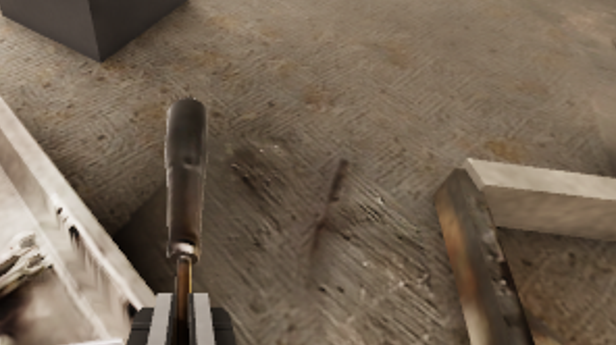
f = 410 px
The surface at column 59, row 279 is how far from the surface at column 506, row 343?
About 24.0 centimetres
How far away from the viewer does the surface at column 506, row 343 sit?
About 23.3 centimetres
For the surface at column 504, row 188 and the surface at column 177, row 150, whose distance to the camera is larger?
The surface at column 504, row 188
Tell me the distance from the viewpoint to the surface at column 38, row 323.
About 19.3 centimetres
At what distance from the camera does the surface at column 107, row 1 appear?
About 31.7 centimetres
